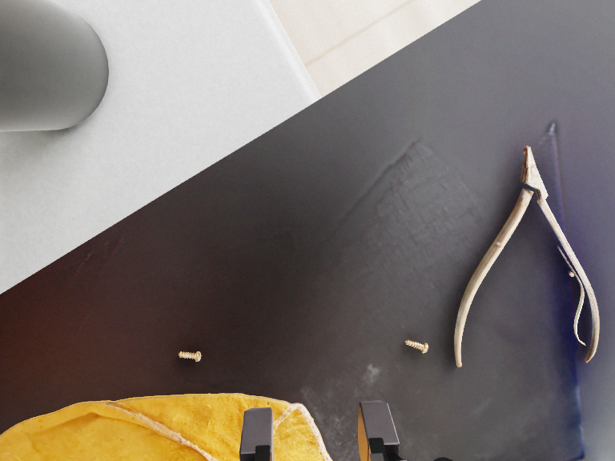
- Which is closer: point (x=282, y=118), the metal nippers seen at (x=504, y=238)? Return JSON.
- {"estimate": "metal nippers seen at (x=504, y=238)"}
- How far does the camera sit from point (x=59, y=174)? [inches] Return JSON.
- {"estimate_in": 25.2}
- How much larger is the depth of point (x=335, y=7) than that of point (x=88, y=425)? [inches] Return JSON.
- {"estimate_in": 25.2}
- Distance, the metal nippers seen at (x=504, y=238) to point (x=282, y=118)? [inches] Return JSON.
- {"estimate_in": 17.6}
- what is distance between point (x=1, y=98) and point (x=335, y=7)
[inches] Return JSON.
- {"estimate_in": 22.8}
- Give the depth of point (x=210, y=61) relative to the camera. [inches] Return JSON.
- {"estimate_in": 24.6}
